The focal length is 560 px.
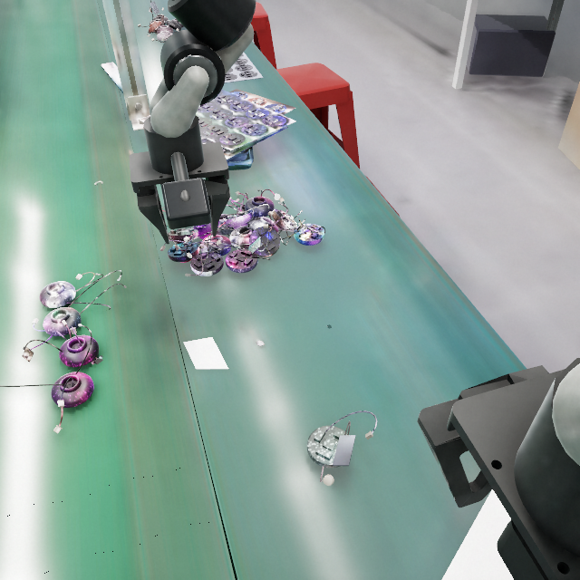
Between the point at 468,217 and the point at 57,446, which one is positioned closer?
the point at 57,446

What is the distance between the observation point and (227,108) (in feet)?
3.270

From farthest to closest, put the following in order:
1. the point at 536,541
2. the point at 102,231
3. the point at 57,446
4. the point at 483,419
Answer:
the point at 102,231, the point at 57,446, the point at 483,419, the point at 536,541

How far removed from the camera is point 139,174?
1.937ft

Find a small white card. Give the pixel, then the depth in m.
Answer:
(205, 352), 0.626 m

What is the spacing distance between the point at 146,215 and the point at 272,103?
50.4cm

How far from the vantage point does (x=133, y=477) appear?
1.687ft

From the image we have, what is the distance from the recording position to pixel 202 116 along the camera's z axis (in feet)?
3.192

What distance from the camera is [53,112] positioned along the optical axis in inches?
43.81

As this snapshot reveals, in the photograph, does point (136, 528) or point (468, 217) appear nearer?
point (136, 528)

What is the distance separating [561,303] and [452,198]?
0.654 metres

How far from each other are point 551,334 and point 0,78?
1.600 meters

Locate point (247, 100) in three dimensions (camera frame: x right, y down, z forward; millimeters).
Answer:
(-78, -349, 1036)

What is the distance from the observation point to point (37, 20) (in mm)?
1579

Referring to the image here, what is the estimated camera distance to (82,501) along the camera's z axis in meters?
0.497

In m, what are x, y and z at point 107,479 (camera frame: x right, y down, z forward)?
(-0.166, 0.173, 0.512)

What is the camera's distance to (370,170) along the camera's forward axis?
2412 mm

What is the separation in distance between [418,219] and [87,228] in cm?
154.2
